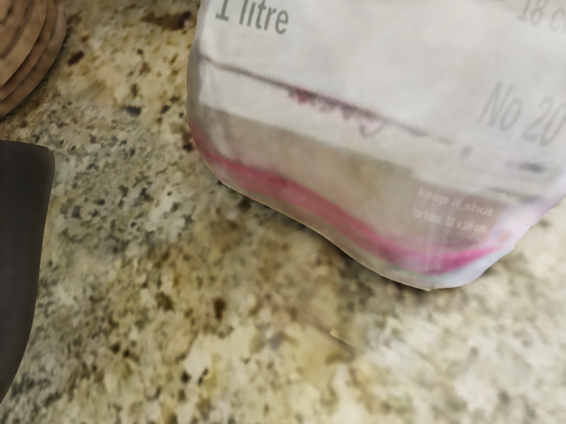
I want to know how far the brown round trivet at (58, 25) is from the brown round disc at (37, 18). Answer in centimeters.
Answer: That's roughly 2.7 centimetres.
Does the brown round trivet at (58, 25) sit beyond the 45 centimetres mark from the camera? (yes/no)
Answer: no
The point at (192, 201) closer than 10 centimetres to the lens? (yes/no)
Answer: no
farther from camera: the point at (354, 159) or the brown round disc at (37, 18)?
Answer: The brown round disc at (37, 18), it's more distant.
